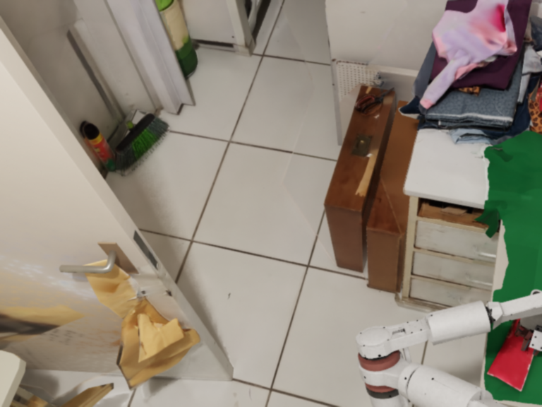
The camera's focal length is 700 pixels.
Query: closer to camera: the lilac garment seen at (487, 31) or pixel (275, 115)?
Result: The lilac garment seen at (487, 31) is nearer.
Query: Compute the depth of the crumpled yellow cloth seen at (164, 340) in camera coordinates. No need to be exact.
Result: I'd say 1.7 metres.
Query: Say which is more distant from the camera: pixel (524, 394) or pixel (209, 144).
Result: Pixel (209, 144) is farther.
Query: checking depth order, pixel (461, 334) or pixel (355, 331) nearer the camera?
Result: Pixel (461, 334) is closer.
